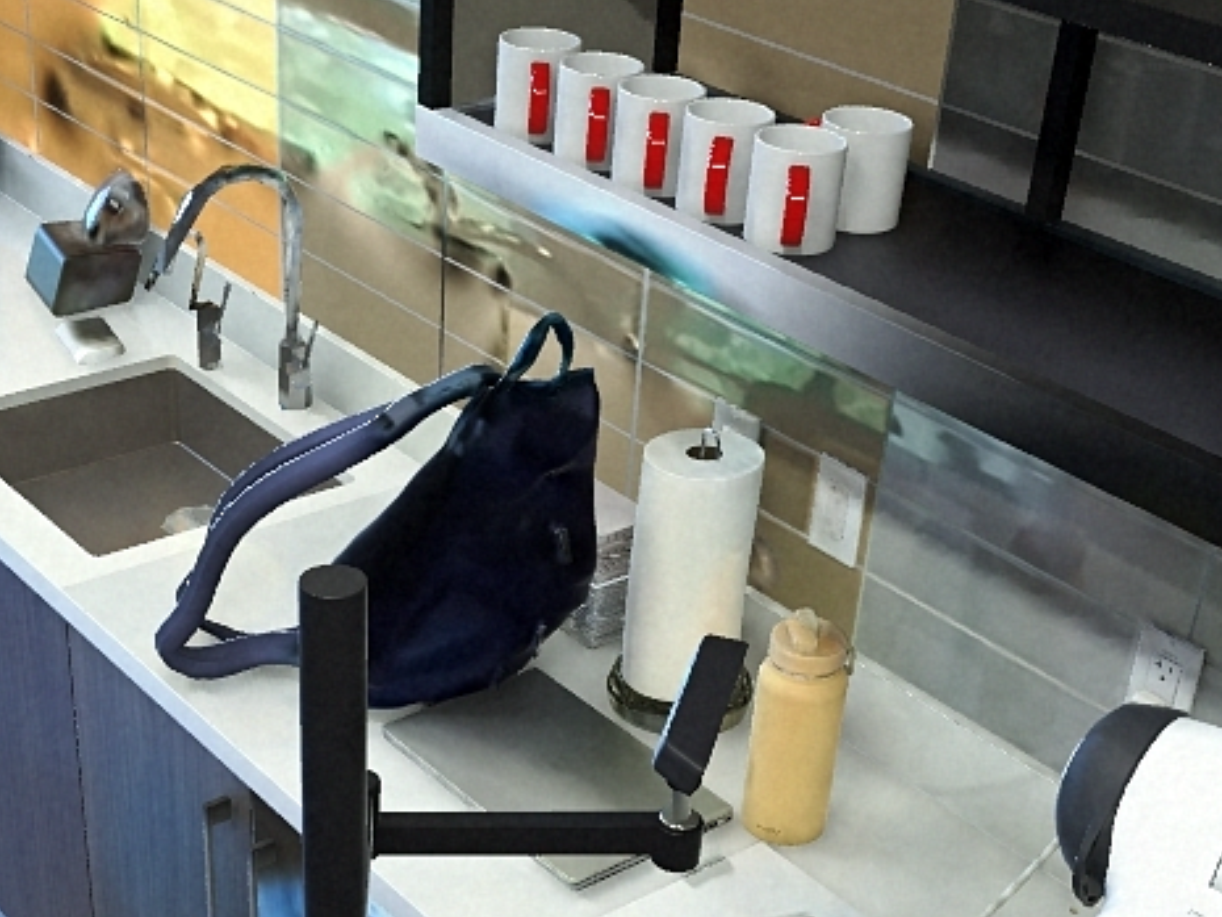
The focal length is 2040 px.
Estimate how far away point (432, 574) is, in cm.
229.7
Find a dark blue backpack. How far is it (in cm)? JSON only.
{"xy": [532, 537], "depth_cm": 232.6}
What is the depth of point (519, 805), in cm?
220.6
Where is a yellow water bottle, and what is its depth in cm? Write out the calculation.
Position in the image: (792, 779)
Opposite edges: (749, 747), (835, 760)
Size in the image = sqrt((835 - 749)^2 + (760 - 747)^2) = 87 px
Real size ≈ 9.0 cm
Depth = focal length * real size / size in the image = 2040 * 9.0 / 87 = 211.0 cm
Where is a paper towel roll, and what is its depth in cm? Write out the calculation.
Position in the image: (676, 526)
Opposite edges: (630, 558), (748, 572)
Size in the image = sqrt((748 - 630)^2 + (572 - 558)^2) = 119 px
Real size ≈ 13.2 cm
Depth = focal length * real size / size in the image = 2040 * 13.2 / 119 = 226.3 cm
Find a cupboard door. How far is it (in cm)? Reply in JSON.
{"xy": [9, 810], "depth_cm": 305.5}
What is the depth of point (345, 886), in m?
1.105
